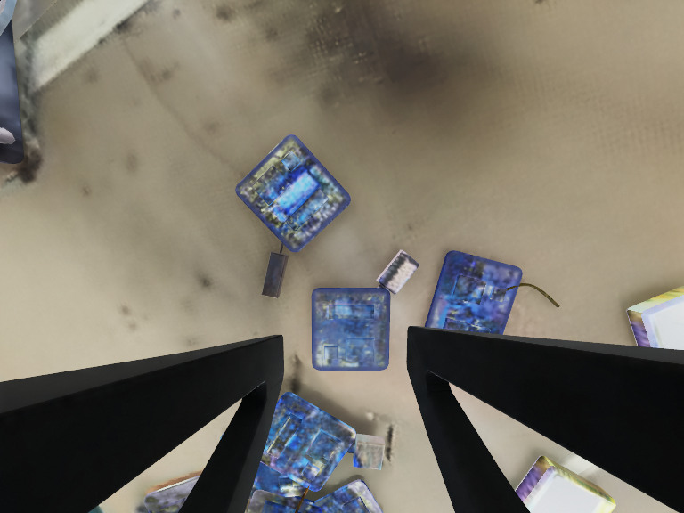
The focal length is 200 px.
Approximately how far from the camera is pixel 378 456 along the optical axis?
7.4 cm

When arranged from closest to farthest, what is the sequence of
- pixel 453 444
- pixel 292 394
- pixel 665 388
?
pixel 665 388, pixel 453 444, pixel 292 394

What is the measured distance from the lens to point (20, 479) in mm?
13

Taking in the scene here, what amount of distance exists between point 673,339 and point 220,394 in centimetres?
14.8

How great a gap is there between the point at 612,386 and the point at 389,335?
0.206ft

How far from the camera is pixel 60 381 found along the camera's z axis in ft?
0.06

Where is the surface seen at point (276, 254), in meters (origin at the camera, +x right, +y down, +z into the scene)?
(-0.024, -0.001, 0.072)

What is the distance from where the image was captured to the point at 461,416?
4.4 centimetres

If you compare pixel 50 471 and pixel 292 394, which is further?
pixel 292 394

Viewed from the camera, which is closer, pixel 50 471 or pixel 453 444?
pixel 50 471

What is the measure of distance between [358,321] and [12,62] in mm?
150

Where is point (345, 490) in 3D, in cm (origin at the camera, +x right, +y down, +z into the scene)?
(0.1, 9.6, 8.1)

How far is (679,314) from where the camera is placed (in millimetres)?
73

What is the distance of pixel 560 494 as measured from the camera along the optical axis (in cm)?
7.8

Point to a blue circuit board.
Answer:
(348, 314)

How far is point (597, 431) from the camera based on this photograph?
18 millimetres

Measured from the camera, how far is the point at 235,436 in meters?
0.04

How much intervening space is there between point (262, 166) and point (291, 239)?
0.03 m
